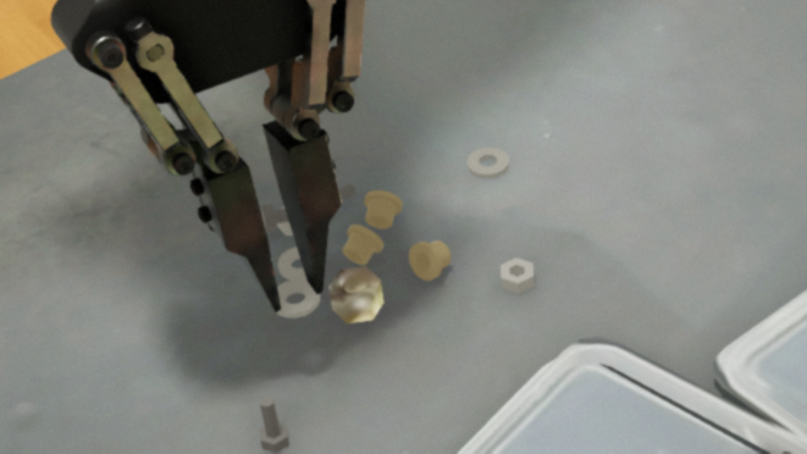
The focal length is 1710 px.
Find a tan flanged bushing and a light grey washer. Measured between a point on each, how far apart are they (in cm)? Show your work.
Tan flanged bushing: at (431, 256), depth ≈ 59.5 cm
Light grey washer: at (299, 308), depth ≈ 55.2 cm
Difference in the image plane ≈ 4.4 cm
Depth difference = 59.5 - 55.2 = 4.3 cm
Straight-line distance = sqrt(difference in the image plane^2 + depth difference^2) = sqrt(4.4^2 + 4.3^2) = 6.2 cm
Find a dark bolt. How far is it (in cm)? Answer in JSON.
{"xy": [270, 432], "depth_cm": 54.4}
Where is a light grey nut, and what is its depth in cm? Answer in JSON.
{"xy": [526, 269], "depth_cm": 59.5}
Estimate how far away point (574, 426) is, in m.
0.544
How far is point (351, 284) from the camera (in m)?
0.593
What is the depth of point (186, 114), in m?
0.490
